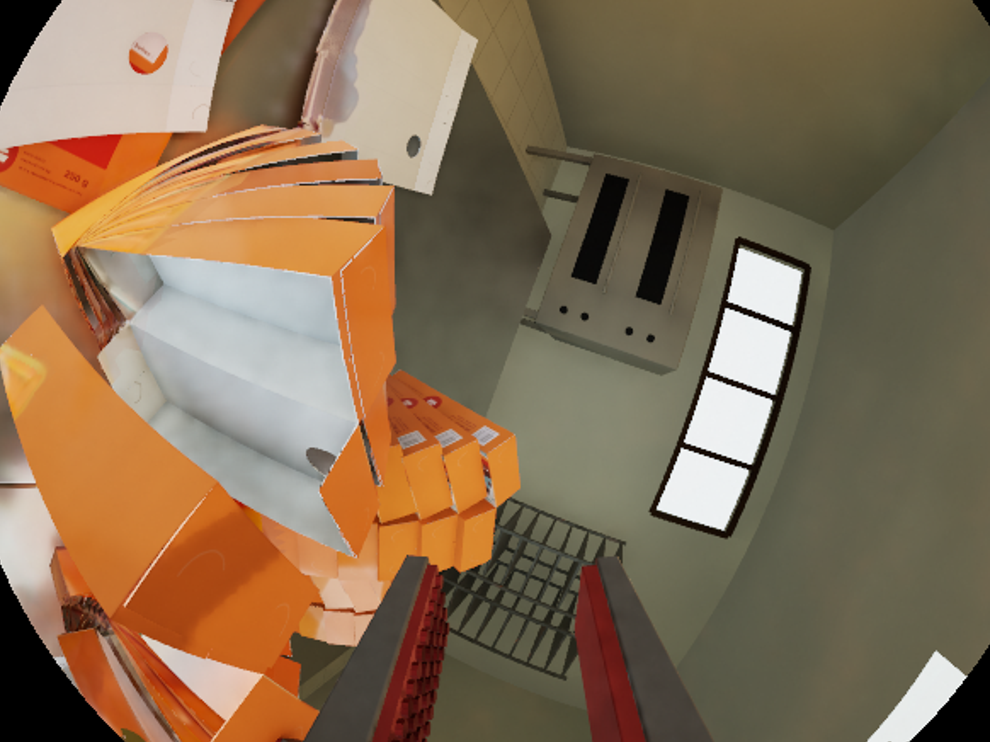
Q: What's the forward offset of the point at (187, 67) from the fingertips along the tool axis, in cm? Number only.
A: 16.5
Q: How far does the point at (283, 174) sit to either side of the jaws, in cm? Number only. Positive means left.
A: +15.8
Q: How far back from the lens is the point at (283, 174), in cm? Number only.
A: 21.6
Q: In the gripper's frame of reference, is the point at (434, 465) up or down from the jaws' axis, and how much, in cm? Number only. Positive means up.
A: -11.5
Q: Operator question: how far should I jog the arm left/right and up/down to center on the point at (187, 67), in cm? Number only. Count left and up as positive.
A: (+29.7, +28.4)
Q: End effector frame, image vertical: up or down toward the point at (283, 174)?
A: up
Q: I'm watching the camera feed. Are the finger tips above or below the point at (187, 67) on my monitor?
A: below
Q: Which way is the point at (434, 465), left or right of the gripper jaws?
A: left
